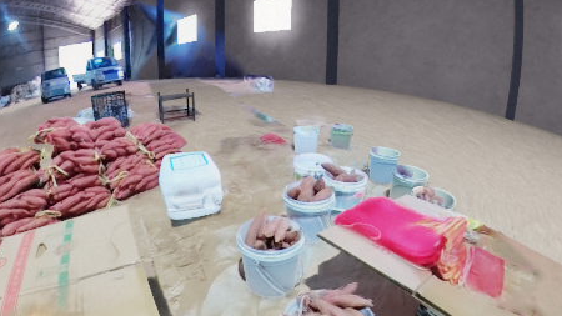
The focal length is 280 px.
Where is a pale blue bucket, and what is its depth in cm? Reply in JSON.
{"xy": [274, 266], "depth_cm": 78.0}
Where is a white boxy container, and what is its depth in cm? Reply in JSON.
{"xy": [185, 176], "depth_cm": 117.8}
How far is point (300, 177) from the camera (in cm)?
138.9
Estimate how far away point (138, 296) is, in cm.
44.3
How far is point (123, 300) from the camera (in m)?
0.429
